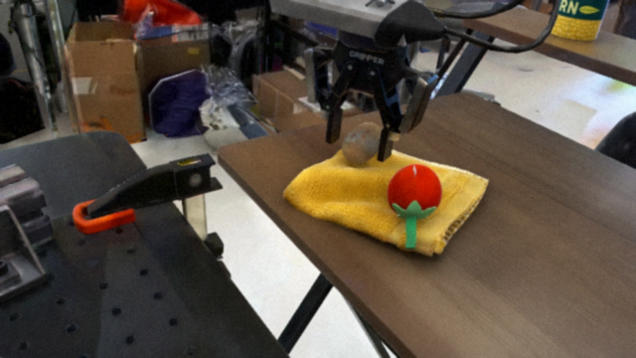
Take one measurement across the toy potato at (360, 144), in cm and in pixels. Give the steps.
Actual size ≈ 4.6 cm
Endpoints: (357, 163), (364, 123)
Apparent size = √((364 − 357)² + (163 − 123)²) = 41 px
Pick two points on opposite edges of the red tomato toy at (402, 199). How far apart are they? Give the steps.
Actual size ≈ 4.6 cm
Endpoints: (387, 191), (429, 214)
Apparent size = √((429 − 387)² + (214 − 191)²) = 48 px
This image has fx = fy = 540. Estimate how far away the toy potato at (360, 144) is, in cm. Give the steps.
Distance from the camera = focal length × actual size ÷ apparent size = 540 × 4.6 ÷ 41 = 60.6 cm
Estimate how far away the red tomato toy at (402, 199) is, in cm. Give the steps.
Distance from the camera = focal length × actual size ÷ apparent size = 540 × 4.6 ÷ 48 = 51.8 cm
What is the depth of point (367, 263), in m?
0.489
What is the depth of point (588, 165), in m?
0.679
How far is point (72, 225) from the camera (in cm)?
38.7
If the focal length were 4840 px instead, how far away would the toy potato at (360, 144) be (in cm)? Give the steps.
Distance from the camera = focal length × actual size ÷ apparent size = 4840 × 4.6 ÷ 41 = 543.0 cm
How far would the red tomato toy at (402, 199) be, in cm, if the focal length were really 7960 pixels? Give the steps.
Distance from the camera = focal length × actual size ÷ apparent size = 7960 × 4.6 ÷ 48 = 762.8 cm
